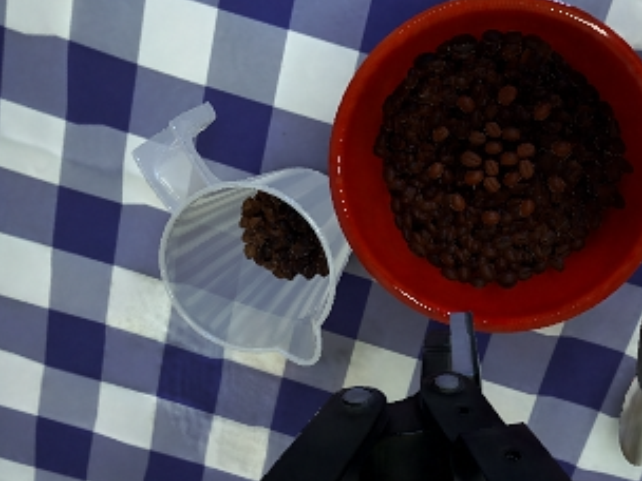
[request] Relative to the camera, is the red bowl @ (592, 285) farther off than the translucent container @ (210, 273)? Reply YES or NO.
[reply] NO
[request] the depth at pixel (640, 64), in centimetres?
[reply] about 22.1 cm
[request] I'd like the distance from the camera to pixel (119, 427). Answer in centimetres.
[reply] about 43.6 cm
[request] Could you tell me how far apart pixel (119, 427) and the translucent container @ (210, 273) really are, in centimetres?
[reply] about 18.5 cm
